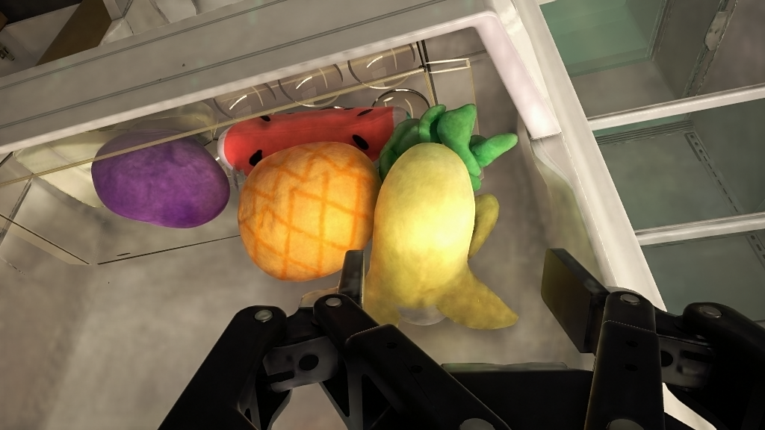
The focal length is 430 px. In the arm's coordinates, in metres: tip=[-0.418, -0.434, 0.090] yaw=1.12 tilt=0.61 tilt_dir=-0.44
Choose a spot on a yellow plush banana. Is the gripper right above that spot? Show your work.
Yellow plush banana: at (426, 237)
Spot straight below the gripper: (431, 118)
Gap right in the picture ≈ -0.005 m
Gap up in the picture ≈ -0.027 m
Picture right, in the arm's axes = (cos(yaw), sin(yaw)) = (cos(1.12), sin(1.12)) = (0.436, 0.900)
Picture up, in the arm's axes = (-sin(yaw), cos(yaw)) = (-0.900, 0.436)
Move = gap right · picture right + gap up · picture up = -0.005 · (0.436, 0.900) + (-0.027) · (-0.900, 0.436) = (0.022, -0.016) m
New position = tip + move = (-0.418, -0.434) + (0.022, -0.016) = (-0.396, -0.450) m
Length of the move = √(0.022² + (-0.016)²) = 0.027 m
Lined up (within 0.02 m)? 0.027 ≥ 0.02, so no
